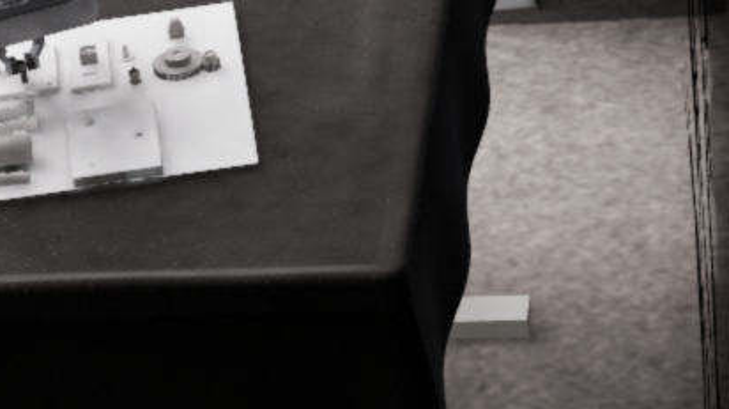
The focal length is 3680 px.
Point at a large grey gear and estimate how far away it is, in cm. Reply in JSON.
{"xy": [174, 69], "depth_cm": 446.1}
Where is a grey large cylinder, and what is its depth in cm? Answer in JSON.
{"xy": [11, 153], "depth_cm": 432.8}
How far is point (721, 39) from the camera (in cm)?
590.1
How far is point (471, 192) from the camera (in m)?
5.63
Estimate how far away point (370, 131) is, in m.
4.32
